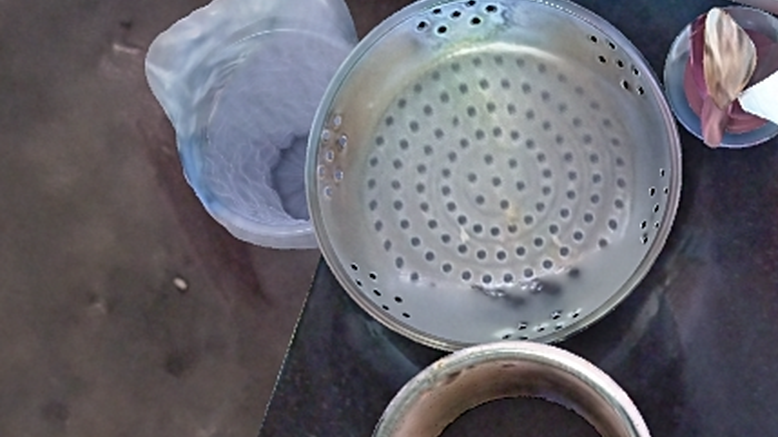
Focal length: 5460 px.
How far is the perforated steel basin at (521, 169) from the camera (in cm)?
453.3
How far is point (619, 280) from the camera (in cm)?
451.6
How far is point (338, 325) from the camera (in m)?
4.56
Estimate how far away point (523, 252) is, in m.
4.55
